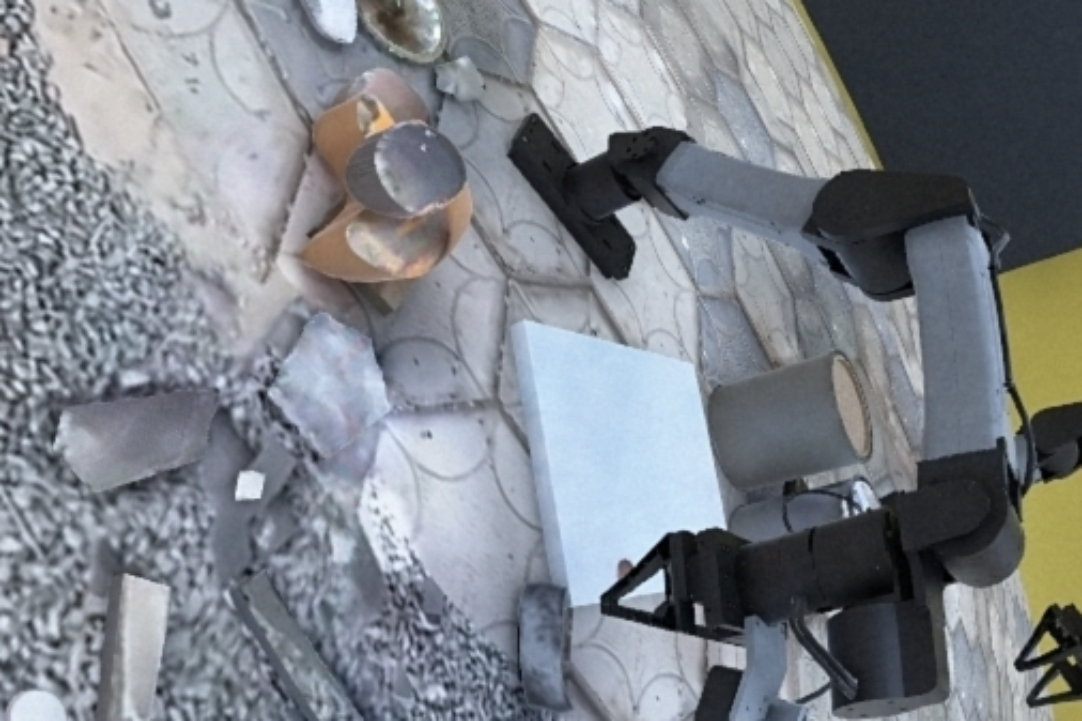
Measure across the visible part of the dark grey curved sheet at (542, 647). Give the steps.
Physical size ≈ 10.4 cm
Edges: (539, 582), (546, 710)
Apparent size = √((546 − 539)² + (710 − 582)²) = 128 px
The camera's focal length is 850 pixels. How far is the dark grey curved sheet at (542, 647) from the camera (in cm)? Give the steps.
Distance from the camera = focal length × physical size ÷ apparent size = 850 × 10.4 ÷ 128 = 69.1 cm
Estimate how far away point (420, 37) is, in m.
0.763
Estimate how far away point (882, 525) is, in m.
0.475
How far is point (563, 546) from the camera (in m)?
0.709
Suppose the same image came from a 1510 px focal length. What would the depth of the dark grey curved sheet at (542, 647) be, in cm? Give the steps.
Distance from the camera = focal length × physical size ÷ apparent size = 1510 × 10.4 ÷ 128 = 122.7 cm
